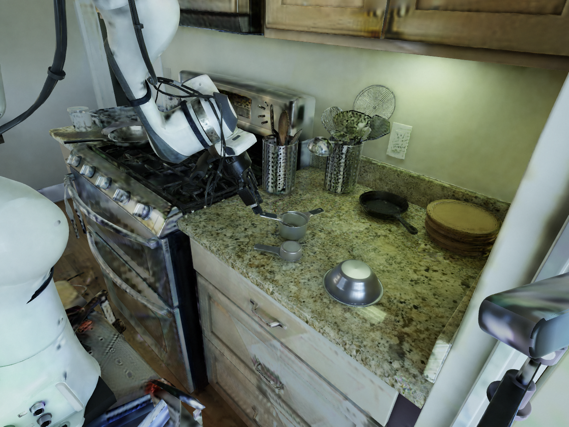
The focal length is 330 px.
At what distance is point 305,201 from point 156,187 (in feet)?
1.660

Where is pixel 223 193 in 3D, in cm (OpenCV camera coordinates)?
(-20.3, -6.6, 109.5)

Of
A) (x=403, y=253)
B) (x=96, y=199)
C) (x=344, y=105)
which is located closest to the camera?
(x=403, y=253)

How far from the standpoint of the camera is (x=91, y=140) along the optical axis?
1.284m

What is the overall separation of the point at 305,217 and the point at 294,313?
1.017ft

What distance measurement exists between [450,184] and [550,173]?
0.726 m

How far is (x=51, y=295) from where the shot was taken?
1.447ft

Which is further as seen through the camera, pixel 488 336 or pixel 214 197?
pixel 214 197

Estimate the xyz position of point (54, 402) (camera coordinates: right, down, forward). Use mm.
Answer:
(-329, 270, 471)

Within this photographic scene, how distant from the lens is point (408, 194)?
44.52 inches

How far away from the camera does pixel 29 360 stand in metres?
0.433

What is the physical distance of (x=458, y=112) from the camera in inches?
37.93

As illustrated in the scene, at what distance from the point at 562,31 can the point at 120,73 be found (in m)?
0.709

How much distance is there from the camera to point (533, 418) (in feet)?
1.544

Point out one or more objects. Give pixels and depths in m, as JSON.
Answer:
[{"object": "silver metal bowl", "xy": [352, 292], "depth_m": 0.715}, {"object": "drawer", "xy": [218, 365], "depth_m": 1.241}, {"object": "silver utensil holder", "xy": [271, 186], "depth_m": 1.133}, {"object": "stove grate", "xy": [158, 191], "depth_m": 1.088}]

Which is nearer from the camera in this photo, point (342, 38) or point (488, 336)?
point (488, 336)

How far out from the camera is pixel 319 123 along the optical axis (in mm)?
1317

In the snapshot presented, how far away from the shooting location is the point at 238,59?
150.2 centimetres
